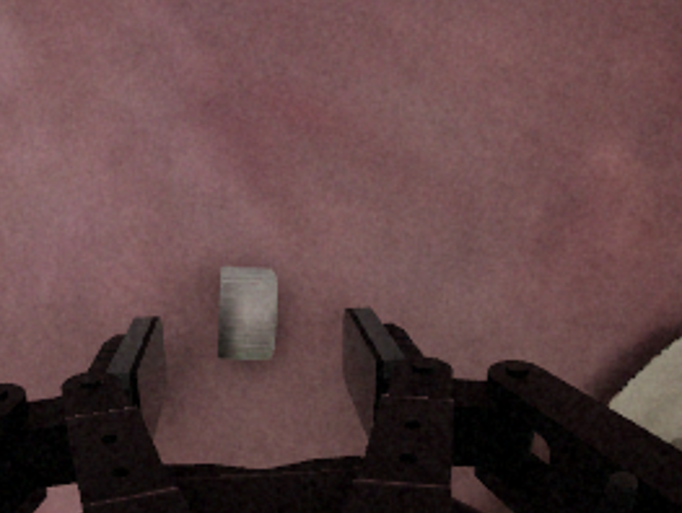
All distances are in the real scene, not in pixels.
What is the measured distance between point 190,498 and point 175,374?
0.124 metres

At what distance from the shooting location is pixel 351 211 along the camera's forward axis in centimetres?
19.0

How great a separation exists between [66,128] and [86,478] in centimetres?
13.3

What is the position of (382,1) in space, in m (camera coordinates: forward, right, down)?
(0.176, 0.015, -0.081)

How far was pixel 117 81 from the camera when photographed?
168mm

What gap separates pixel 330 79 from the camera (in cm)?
17.9

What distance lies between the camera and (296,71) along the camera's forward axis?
177mm

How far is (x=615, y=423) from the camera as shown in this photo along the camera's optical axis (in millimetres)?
91

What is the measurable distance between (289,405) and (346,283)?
0.049m

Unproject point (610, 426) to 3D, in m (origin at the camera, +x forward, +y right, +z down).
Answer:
(0.091, 0.046, 0.029)

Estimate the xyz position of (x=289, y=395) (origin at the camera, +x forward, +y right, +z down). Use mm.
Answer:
(203, -18, 49)

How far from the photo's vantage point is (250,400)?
20.1cm

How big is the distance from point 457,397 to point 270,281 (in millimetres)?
74

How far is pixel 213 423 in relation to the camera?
20.1 cm

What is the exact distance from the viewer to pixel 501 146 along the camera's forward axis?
0.194 m

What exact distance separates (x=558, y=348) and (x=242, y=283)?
0.128 m

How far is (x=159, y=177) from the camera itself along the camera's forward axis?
177mm

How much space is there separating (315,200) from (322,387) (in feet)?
0.217
